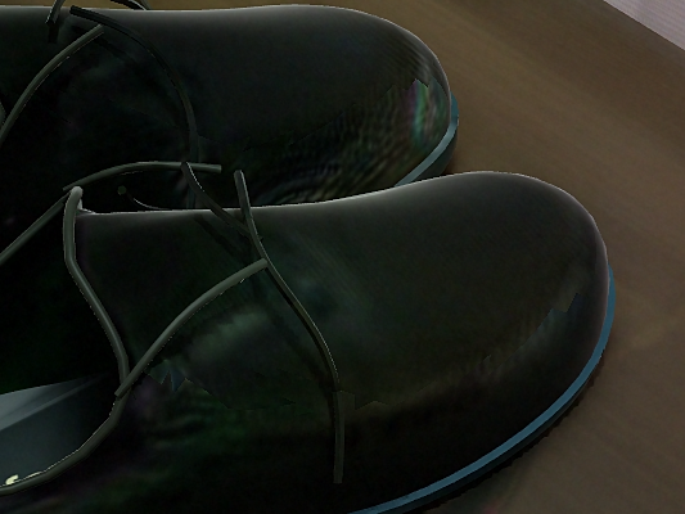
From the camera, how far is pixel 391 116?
22.07 inches

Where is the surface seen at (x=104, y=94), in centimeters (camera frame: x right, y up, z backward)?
(-7.0, 4.8, -50.3)

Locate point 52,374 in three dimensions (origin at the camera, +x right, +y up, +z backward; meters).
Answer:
(-0.085, -0.034, -0.498)

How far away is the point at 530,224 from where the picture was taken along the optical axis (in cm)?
51.6

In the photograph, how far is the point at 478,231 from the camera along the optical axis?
50.6cm

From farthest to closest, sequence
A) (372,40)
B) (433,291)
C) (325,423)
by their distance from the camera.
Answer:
(372,40)
(433,291)
(325,423)

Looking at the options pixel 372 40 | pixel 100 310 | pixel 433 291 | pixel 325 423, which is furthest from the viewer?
pixel 372 40

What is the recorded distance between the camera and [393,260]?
48.4 cm

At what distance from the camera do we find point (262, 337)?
448 millimetres

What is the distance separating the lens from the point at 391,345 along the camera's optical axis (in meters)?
0.470

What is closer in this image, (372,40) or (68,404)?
(68,404)

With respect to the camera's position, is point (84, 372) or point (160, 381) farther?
point (84, 372)

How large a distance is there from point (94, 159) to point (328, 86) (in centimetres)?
8.4

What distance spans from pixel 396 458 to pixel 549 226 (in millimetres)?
91

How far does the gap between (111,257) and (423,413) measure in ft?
0.322

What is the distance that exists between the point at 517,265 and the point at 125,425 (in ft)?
0.448

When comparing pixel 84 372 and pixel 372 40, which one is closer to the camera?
pixel 84 372

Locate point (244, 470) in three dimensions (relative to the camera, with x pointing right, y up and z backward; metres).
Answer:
(-0.026, -0.056, -0.448)

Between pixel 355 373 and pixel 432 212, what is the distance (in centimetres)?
6.7

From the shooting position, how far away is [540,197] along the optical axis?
0.527m

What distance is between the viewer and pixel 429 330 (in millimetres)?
480

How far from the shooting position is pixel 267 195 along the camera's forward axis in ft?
1.768

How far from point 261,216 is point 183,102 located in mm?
55
